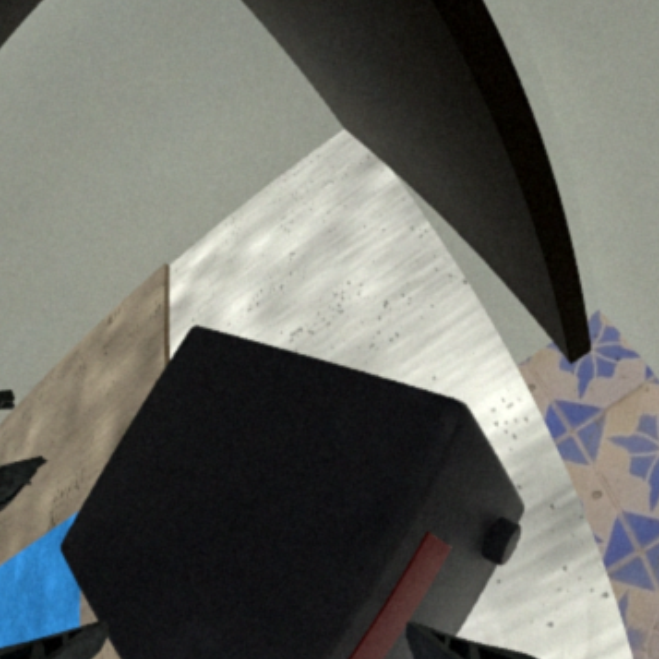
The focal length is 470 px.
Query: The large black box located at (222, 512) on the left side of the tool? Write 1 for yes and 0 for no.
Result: 1
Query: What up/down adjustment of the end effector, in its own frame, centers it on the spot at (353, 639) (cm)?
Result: Go 1.9 cm down.
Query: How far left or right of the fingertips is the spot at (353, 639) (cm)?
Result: It's 3.2 cm right.
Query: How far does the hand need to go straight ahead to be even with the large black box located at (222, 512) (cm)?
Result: I'd say 7.8 cm.
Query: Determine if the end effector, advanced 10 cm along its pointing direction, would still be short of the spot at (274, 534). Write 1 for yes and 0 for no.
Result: 0
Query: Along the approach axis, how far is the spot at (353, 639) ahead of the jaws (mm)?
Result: Around 24 mm forward.
